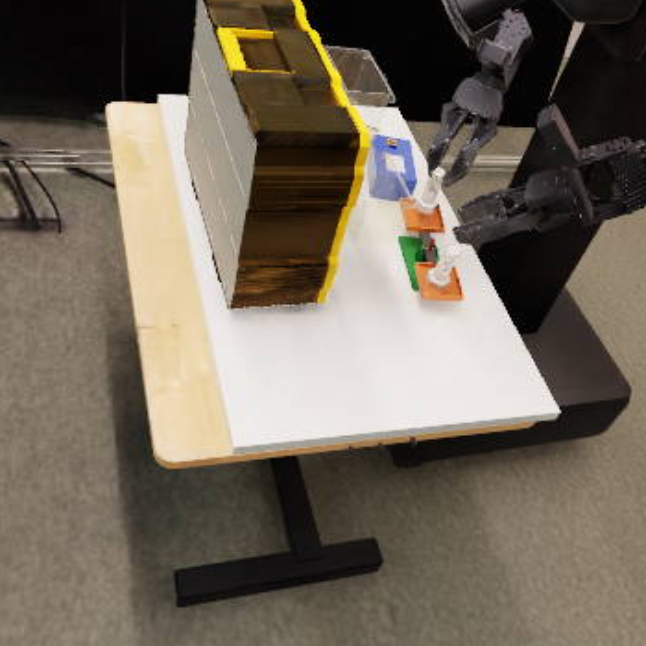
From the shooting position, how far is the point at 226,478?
5.463 feet

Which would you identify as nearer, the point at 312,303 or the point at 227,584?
the point at 312,303

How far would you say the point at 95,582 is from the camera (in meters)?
1.46

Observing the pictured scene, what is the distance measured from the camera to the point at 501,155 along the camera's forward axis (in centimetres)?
280.9

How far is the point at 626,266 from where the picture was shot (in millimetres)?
2505

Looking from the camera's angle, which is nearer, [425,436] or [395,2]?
[425,436]

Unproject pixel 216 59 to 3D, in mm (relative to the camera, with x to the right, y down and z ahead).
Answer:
(-147, -366, 1094)

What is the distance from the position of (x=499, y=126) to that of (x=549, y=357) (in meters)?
1.45

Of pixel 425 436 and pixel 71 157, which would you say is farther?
pixel 71 157

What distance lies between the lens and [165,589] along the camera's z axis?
4.840ft

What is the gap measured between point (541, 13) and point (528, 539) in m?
1.80

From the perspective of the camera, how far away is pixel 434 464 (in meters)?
1.80

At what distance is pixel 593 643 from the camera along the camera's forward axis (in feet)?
5.15

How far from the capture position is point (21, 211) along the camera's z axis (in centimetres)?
209.7

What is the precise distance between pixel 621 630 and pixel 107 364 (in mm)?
1280

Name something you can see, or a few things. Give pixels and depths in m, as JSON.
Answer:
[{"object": "balance scale", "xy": [412, 248], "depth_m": 1.334}]

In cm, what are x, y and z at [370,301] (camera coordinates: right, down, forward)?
(7.6, -3.4, 122.9)

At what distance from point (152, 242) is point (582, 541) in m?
1.18
